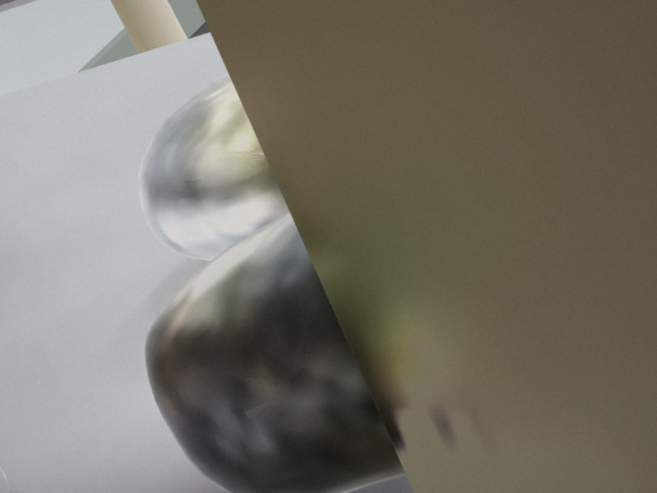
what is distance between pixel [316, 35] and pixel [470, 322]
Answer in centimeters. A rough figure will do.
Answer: About 5 centimetres
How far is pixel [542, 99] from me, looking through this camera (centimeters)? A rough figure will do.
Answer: About 48 centimetres
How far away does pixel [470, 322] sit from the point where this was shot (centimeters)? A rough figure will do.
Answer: About 50 centimetres
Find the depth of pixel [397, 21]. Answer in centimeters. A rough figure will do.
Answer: About 48 centimetres
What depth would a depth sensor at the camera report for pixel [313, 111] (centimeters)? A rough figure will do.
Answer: About 49 centimetres
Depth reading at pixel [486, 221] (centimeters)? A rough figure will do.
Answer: About 49 centimetres
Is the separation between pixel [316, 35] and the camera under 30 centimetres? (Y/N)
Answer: N
